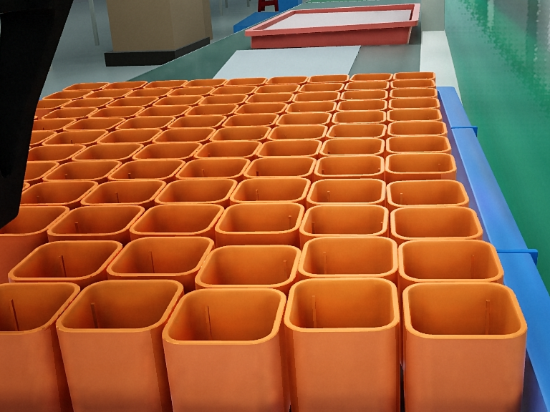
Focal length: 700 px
**Find the depth of the orange open-top container at (414, 141).**
Roughly 365mm.

**How far does pixel (267, 171) lie from the point of view of this shot?**
About 346mm from the camera.

**For pixel (208, 80) and pixel (373, 33), whose distance to the camera is larger?**
I think pixel (373, 33).

**In three-dimensional space, how far apart are pixel (373, 33) and the orange open-top container at (414, 141)?**
The distance is about 739mm.

